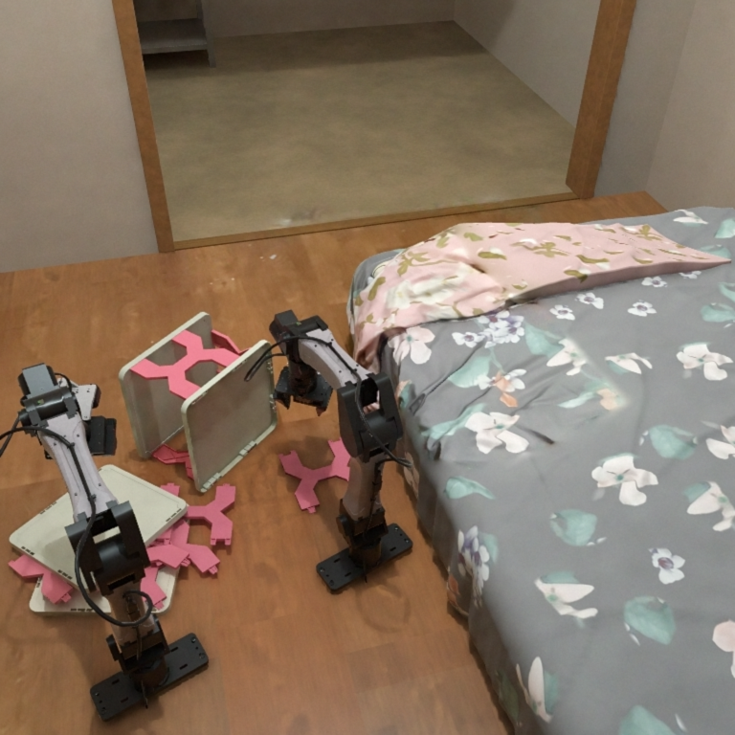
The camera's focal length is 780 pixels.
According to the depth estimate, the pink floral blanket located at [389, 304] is one hundred seventy-seven centimetres from the camera.
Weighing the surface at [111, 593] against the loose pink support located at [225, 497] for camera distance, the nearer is the surface at [111, 593].
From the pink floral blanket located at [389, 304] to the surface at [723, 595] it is ninety centimetres.
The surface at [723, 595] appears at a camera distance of one hundred twenty-five centimetres.
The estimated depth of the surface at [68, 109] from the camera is two hundred twelve centimetres.
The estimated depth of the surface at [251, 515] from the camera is one hundred sixty-eight centimetres.
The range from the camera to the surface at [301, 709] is one hundred thirty-six centimetres.
